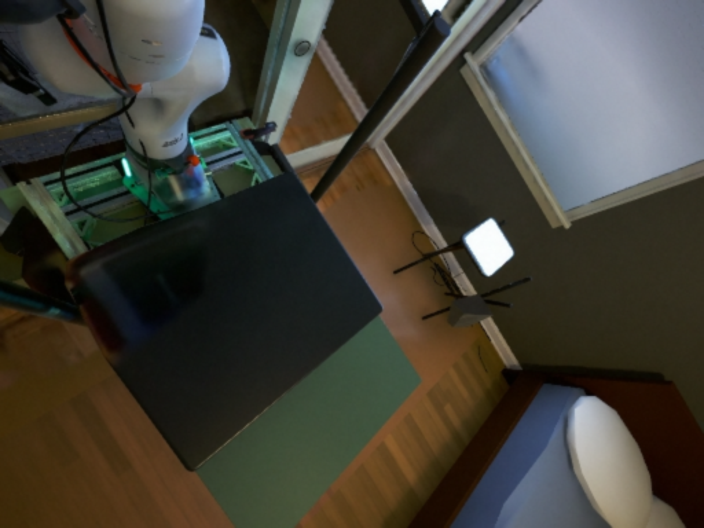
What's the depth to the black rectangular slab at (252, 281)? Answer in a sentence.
That's 26.1 inches.
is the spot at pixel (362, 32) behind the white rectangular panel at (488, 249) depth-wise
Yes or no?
no
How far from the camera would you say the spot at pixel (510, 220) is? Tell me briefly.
Close to 69.5 inches.
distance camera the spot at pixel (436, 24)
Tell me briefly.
Around 15.9 inches.
